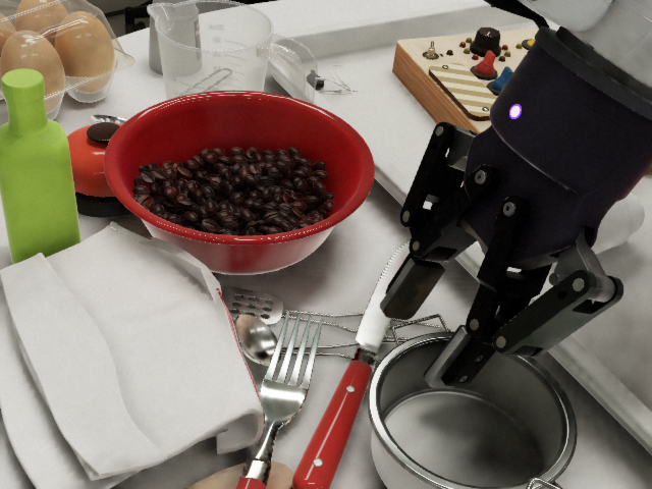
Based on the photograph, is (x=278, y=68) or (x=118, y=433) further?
(x=278, y=68)

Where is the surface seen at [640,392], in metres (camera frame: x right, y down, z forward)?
(0.173, 0.081, 0.454)

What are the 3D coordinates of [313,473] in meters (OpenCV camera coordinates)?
(-0.006, 0.107, 0.387)

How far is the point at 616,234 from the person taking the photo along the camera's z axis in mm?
524

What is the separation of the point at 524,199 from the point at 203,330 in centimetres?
17.1

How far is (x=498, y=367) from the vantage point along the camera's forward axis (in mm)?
430

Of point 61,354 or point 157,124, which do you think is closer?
point 61,354

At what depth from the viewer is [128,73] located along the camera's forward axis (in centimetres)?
68.7

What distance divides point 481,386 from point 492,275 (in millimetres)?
86

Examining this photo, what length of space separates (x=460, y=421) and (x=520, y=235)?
111 millimetres

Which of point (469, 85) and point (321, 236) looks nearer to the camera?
point (321, 236)

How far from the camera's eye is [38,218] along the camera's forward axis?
470 mm

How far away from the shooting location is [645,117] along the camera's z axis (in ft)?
1.112

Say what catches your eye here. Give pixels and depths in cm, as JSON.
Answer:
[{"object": "red handled fork", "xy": [292, 399], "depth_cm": 42.5}, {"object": "dish towel", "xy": [149, 340], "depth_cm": 42.1}]

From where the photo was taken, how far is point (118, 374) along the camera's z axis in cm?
40.9

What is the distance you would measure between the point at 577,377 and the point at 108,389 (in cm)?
25.0

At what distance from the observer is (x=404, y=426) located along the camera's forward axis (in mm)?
426

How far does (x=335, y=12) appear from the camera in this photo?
81.8cm
